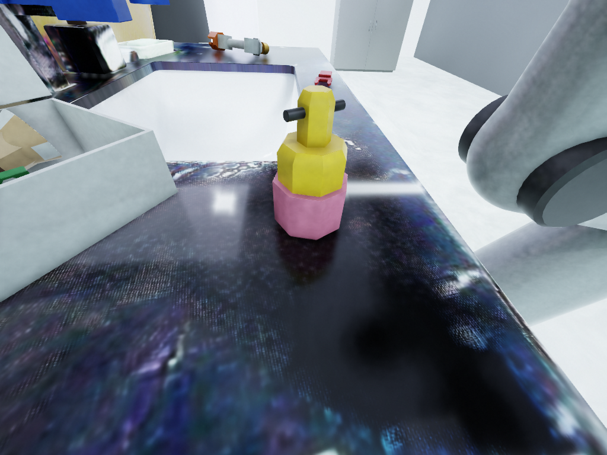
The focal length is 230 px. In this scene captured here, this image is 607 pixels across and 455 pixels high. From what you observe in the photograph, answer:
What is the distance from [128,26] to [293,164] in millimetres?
821

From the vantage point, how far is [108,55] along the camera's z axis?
16.00 inches

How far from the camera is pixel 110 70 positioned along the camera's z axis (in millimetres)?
413

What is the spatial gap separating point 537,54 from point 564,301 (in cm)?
40.9

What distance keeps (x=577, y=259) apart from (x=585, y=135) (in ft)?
0.964

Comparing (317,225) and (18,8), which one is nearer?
(317,225)

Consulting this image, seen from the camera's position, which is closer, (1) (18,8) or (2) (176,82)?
(1) (18,8)

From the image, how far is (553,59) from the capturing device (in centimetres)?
21.5

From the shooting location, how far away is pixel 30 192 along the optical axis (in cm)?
10.5

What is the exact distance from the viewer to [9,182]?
99 mm

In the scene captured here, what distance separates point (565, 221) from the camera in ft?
0.844

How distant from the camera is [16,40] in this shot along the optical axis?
0.290 m

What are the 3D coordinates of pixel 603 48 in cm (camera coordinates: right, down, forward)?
(24.0, -14.4, 18.8)

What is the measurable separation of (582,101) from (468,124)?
0.122 metres

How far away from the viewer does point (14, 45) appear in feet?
0.514

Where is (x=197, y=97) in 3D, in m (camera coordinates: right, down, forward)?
(-0.247, -0.302, 0.544)

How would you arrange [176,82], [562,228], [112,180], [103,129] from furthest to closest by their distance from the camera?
[176,82] → [562,228] → [103,129] → [112,180]
